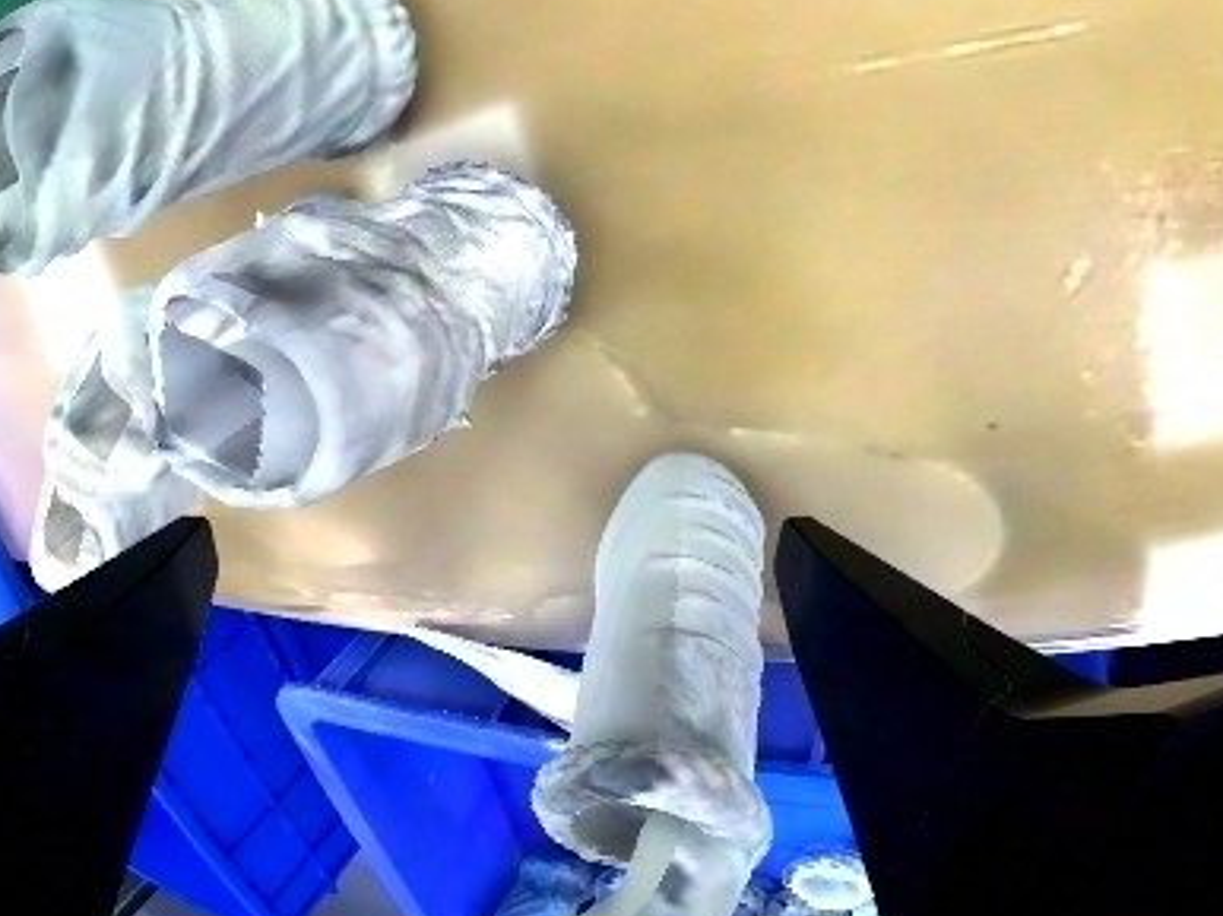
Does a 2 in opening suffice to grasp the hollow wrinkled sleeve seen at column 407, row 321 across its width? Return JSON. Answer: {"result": false}
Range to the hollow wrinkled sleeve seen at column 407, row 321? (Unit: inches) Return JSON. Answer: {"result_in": 6.5}
